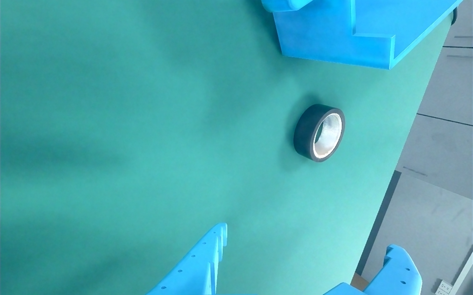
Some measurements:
<question>What's the planar correction from the current tool axis to the surface at (191, 42) (millimetres)?</question>
<answer>left by 35 / up by 99</answer>
<question>Am I supposed to move up or down in my camera frame to point at the surface at (227, 292)?</question>
<answer>down</answer>
<question>The surface at (369, 91) is the target. How far do I shift sideways and vertically to align (millimetres)?</question>
<answer>right by 143 / up by 69</answer>
<question>Is the surface at (227, 292) found on the right side of the jaws from the camera's view? True or false?</question>
<answer>False.</answer>
